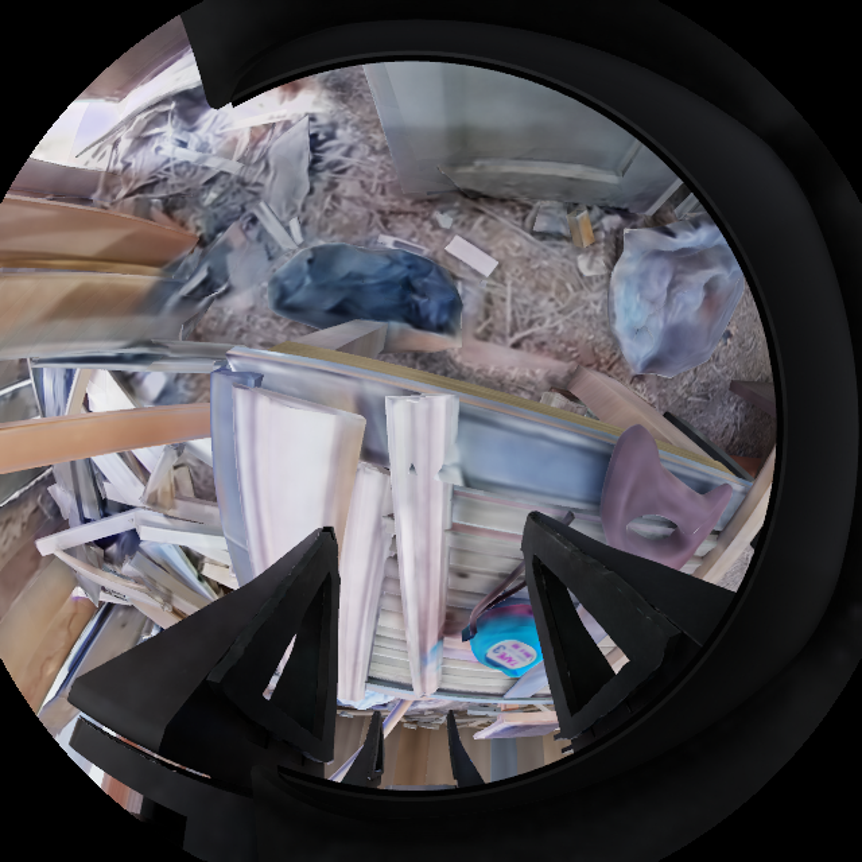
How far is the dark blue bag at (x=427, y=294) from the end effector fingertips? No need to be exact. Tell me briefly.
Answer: About 16 inches straight-line.
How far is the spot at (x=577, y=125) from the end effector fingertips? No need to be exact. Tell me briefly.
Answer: About 16 inches straight-line.
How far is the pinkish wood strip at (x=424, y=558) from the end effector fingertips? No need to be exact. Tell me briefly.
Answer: About 4 inches straight-line.
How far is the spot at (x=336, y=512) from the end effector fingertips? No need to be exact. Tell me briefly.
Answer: About 3 inches straight-line.
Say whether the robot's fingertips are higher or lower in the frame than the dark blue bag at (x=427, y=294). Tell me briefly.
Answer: In the frame, the robot's fingertips appear lower than the dark blue bag at (x=427, y=294).
